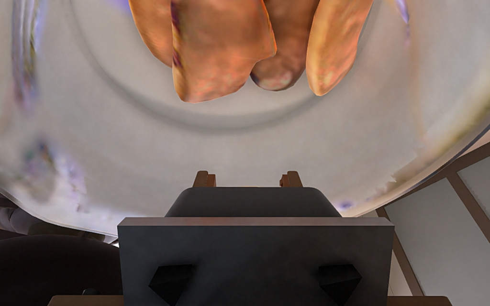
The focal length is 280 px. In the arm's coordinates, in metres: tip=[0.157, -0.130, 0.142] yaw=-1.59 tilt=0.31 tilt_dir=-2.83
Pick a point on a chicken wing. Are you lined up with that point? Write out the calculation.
Chicken wing: pixel (205, 45)
Going straight down, the gripper lands at: (234, 87)
Gap right in the picture ≈ -0.014 m
Gap up in the picture ≈ 0.030 m
Picture right, in the arm's axes = (cos(yaw), sin(yaw)) = (cos(-1.59), sin(-1.59)) = (-0.019, -1.000)
Picture up, in the arm's axes = (-sin(yaw), cos(yaw)) = (1.000, -0.019)
Move = gap right × picture right + gap up × picture up = -0.014 × (-0.019, -1.000) + 0.030 × (1.000, -0.019) = (0.030, 0.013) m
Target = tip + move = (0.157, -0.130) + (0.030, 0.013) = (0.187, -0.117) m
Distance to move = √(0.030² + 0.013²) = 0.033 m
Lined up (within 0.02 m)? 0.033 ≥ 0.02, so no
